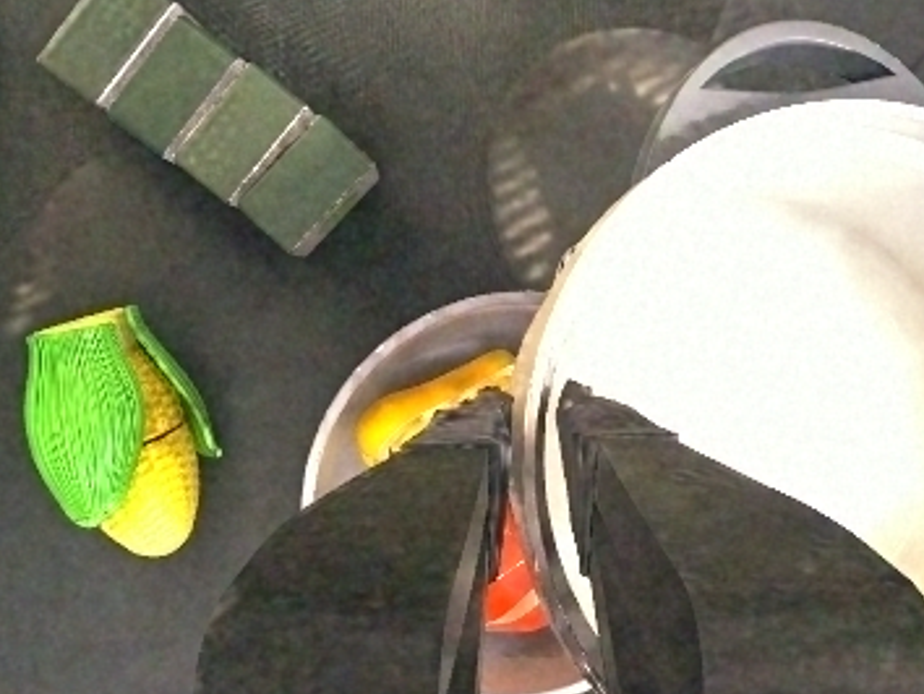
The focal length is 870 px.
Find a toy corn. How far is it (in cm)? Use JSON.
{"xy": [90, 366], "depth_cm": 24.9}
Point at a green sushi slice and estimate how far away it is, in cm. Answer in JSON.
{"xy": [157, 103], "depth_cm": 25.0}
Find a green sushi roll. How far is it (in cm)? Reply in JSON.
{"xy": [95, 45], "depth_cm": 24.8}
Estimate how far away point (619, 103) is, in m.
0.299
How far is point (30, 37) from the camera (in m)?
0.284
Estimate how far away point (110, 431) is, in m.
0.247
